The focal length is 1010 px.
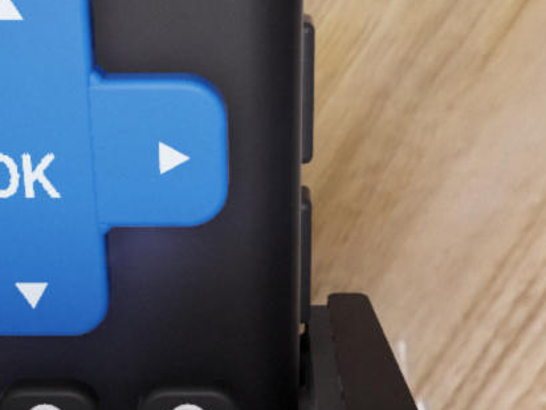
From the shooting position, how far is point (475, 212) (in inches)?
8.97

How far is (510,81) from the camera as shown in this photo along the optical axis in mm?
216

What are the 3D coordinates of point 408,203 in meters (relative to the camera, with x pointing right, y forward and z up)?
(0.030, 0.227, 0.000)

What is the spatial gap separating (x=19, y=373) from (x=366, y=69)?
14.7 cm

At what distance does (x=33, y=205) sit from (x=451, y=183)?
16.4 centimetres

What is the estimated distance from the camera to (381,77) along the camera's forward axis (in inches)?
8.47

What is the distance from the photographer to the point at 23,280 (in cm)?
7.4

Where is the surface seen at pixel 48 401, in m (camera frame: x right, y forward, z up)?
(-0.017, 0.079, -0.015)

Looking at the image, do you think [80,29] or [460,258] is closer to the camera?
[80,29]

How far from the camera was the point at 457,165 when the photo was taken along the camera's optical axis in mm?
223

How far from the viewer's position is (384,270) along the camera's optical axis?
0.234 meters

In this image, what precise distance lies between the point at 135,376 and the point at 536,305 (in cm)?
17.4

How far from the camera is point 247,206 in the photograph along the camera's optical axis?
7.4cm

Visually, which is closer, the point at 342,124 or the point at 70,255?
the point at 70,255

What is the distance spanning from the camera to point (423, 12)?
0.209 m

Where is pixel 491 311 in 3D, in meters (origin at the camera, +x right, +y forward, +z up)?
(0.051, 0.238, -0.025)

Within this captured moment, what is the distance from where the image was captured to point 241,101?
2.78 inches
